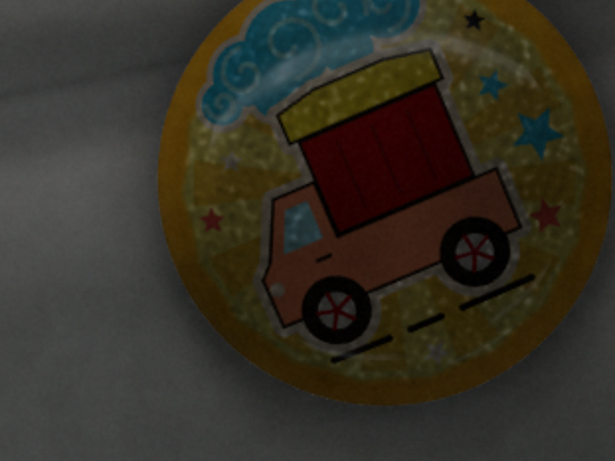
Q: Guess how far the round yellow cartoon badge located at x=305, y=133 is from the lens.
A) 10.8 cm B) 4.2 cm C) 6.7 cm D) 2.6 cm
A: A) 10.8 cm
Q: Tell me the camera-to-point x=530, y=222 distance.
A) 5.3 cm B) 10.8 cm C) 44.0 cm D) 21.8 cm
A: B) 10.8 cm
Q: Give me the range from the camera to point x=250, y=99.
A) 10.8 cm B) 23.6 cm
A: A) 10.8 cm
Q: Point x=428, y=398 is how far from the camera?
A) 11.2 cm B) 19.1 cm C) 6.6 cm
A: A) 11.2 cm
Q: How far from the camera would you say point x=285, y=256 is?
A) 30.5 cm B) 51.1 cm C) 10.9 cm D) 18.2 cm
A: C) 10.9 cm
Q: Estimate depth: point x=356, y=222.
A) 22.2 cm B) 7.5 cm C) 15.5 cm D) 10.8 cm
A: D) 10.8 cm
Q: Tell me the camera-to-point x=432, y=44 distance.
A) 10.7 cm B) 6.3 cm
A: A) 10.7 cm
